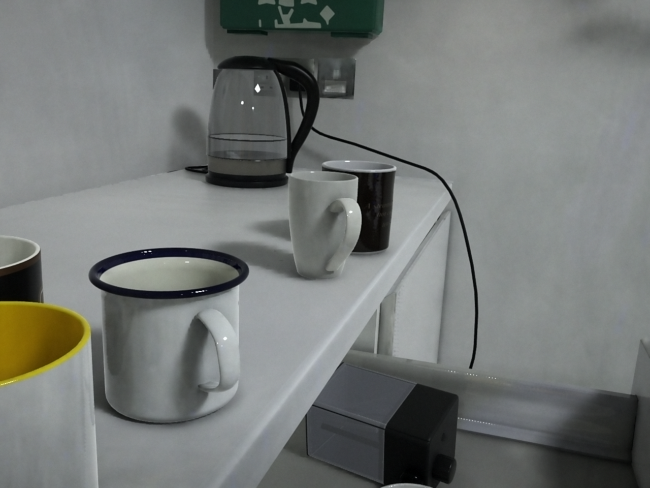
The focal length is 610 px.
The white mug at x=151, y=349 is at a depth of 33.0 cm.
Judging by eye, the clear glass kettle at x=237, y=115 is 110.5 cm from the camera.
The z-distance from the camera to the spot at x=570, y=116 is 121.7 cm.
Ranking the plain mug at x=323, y=234 and the spot at x=249, y=238 by depth, the farther comes out as the spot at x=249, y=238.
In the comparison between the spot at x=139, y=425 and the rectangular container at x=374, y=400, the closer to the camera is the spot at x=139, y=425.
The distance from the camera to the spot at x=369, y=315 is 60.9 cm.
The spot at x=417, y=338 has a depth from the camera of 102.0 cm.
The spot at x=572, y=225 is at a depth of 126.3 cm.
